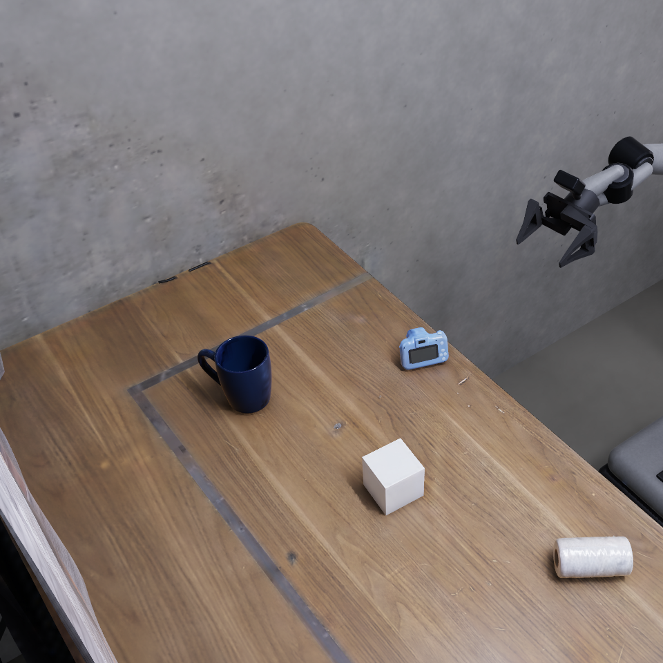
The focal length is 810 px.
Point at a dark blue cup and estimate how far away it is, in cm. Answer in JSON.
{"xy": [248, 394], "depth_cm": 124.9}
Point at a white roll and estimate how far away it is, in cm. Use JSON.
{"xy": [565, 552], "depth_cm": 106.2}
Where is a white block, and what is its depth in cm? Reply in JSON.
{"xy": [394, 468], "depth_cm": 113.8}
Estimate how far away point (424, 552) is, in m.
1.117
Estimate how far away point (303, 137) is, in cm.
155.4
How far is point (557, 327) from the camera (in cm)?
262.1
